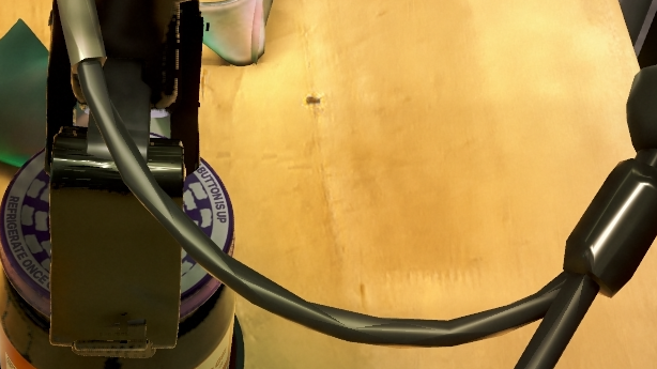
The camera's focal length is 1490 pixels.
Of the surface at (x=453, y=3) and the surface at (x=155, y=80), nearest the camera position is the surface at (x=155, y=80).
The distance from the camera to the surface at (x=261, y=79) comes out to 637 millimetres.
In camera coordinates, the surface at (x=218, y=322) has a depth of 431 millimetres.
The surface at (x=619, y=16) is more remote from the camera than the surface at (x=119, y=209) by 390 millimetres.
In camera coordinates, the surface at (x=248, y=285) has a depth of 225 millimetres.
